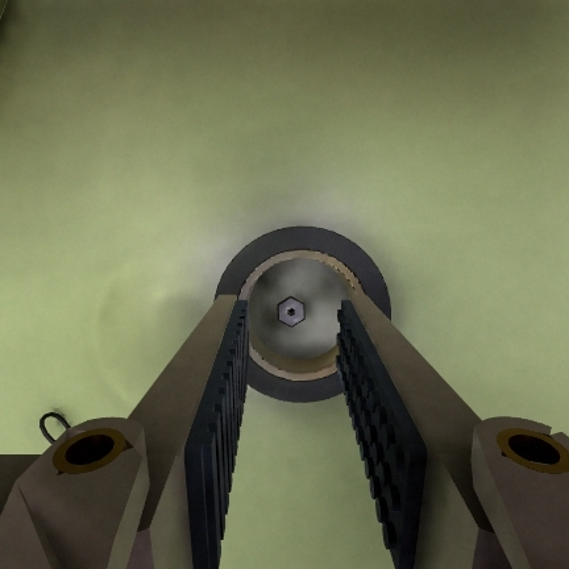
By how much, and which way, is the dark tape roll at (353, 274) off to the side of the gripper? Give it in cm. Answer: 2.0 cm right, more or less.
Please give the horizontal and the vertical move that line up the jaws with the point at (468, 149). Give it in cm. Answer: I'd say 6.4 cm right and 4.6 cm up.
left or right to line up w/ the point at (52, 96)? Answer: Pretty sure it's left.
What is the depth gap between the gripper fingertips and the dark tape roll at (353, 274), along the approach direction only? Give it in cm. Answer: The dark tape roll at (353, 274): 3.2 cm.
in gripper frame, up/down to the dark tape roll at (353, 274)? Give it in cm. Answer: 0.7 cm up in the wrist view.
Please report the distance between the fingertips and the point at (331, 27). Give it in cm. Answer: The point at (331, 27) is 11.2 cm away.
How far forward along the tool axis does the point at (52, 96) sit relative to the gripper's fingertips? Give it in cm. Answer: About 6.3 cm.
